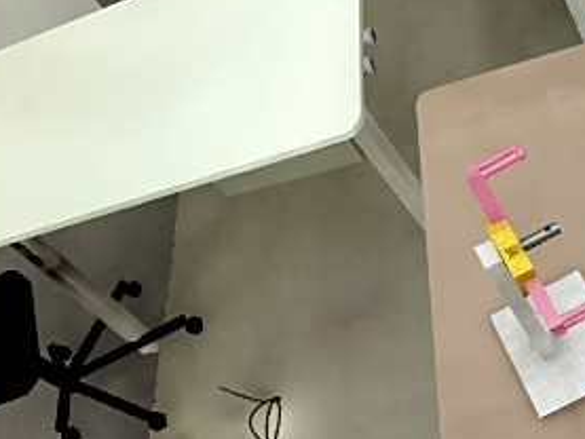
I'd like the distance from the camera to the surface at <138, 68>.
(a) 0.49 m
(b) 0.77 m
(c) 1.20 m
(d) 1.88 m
(d)
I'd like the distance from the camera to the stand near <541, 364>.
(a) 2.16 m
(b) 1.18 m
(b)
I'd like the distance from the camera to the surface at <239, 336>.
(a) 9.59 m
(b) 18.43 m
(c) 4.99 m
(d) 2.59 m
(d)
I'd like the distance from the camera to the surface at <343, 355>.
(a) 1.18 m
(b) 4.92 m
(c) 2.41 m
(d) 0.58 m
(c)
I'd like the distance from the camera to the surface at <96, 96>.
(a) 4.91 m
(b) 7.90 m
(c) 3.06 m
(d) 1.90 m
(d)
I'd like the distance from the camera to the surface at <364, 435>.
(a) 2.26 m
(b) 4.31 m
(a)
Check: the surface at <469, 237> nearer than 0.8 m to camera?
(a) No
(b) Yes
(a)
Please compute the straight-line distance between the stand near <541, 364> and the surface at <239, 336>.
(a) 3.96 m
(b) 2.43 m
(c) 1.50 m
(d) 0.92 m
(c)
